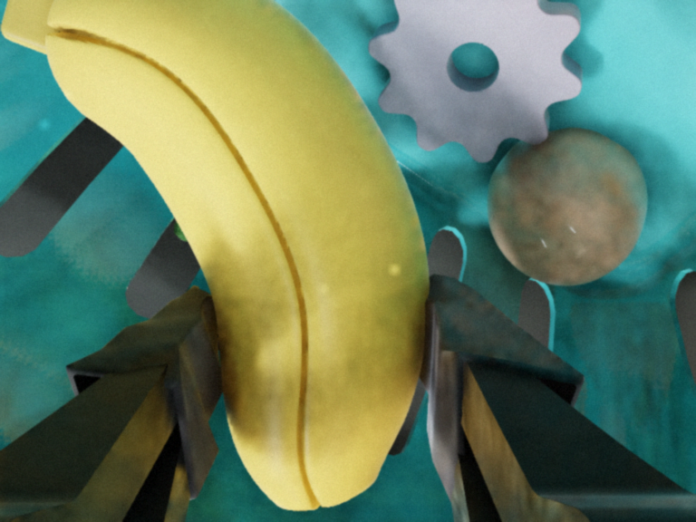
camera range to the yellow banana near column 189, row 112: 103 millimetres
the point at column 130, row 100 distance from lens: 106 millimetres
the point at column 130, row 100–the yellow banana near column 189, row 112 distance: 10 millimetres
the point at column 403, row 274 behind the point at column 487, row 441 (depth): 21 millimetres
